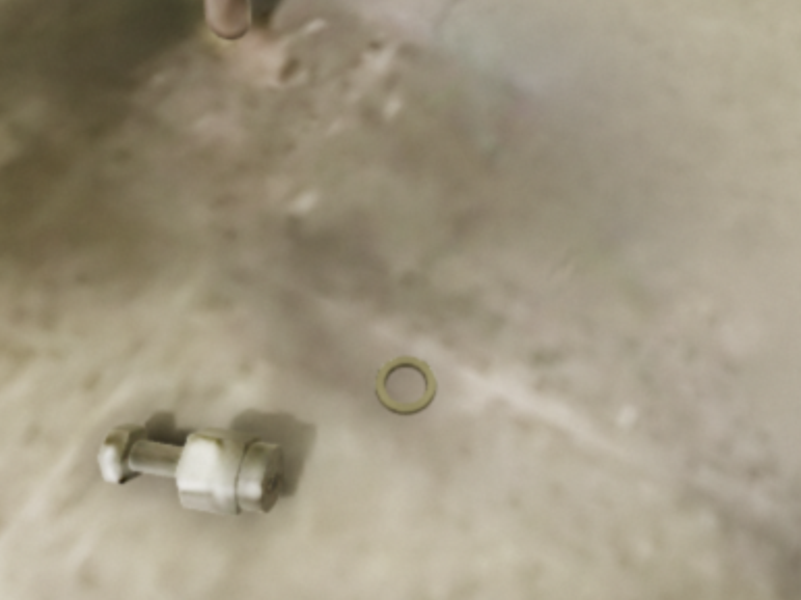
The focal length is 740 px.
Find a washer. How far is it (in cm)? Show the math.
Location: (382, 376)
Opposite edges: (384, 363), (427, 406)
Span in pixels = sqrt((427 - 384)**2 + (406 - 363)**2) = 61 px
Actual span ~ 1.8 cm
Distance = focal length * actual span / span in pixels = 740 * 1.8 / 61 = 21.8 cm
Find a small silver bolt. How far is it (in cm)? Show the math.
Location: (210, 476)
Opposite edges: (99, 451), (282, 481)
Span in pixels = sqrt((282 - 99)**2 + (481 - 451)**2) = 185 px
Actual span ~ 4.7 cm
Distance = focal length * actual span / span in pixels = 740 * 4.7 / 185 = 18.8 cm
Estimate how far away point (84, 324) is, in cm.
22.2
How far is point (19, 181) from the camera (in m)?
0.246
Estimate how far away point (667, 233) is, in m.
0.237
